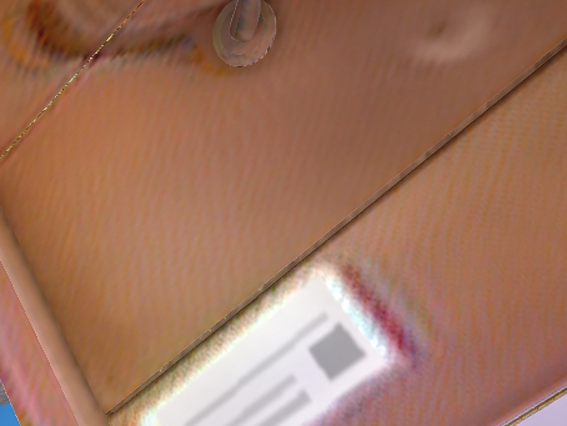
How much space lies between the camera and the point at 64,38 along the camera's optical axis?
9.81 inches

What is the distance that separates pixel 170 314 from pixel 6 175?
0.321 feet

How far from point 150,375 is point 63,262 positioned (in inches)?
2.25

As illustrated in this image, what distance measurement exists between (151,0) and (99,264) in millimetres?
98

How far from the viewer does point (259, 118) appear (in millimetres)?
207

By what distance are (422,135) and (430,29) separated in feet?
0.10

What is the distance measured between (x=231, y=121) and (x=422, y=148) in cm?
6.5

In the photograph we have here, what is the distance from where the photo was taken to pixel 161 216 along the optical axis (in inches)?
8.74

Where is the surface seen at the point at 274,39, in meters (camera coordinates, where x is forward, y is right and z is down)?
(0.206, -0.003, -0.056)

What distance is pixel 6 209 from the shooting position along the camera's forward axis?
0.840ft

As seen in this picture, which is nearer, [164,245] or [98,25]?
[164,245]

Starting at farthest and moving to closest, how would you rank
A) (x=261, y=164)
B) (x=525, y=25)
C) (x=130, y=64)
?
(x=130, y=64), (x=261, y=164), (x=525, y=25)

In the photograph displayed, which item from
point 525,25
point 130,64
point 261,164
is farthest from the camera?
point 130,64

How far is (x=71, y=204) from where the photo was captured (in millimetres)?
241

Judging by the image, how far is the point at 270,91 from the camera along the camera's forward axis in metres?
0.21

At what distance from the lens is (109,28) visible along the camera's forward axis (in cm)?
23.9

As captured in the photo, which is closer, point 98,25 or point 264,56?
point 264,56

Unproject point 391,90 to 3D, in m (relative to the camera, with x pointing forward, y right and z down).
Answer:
(0.188, 0.032, -0.036)

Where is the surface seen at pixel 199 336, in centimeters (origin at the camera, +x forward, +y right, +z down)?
(21.2, -2.8, 4.1)

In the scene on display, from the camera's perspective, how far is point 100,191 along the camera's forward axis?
0.23 m

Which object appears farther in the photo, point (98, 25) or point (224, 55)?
point (98, 25)

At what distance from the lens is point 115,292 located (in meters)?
0.23

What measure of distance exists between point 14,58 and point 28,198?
0.196ft
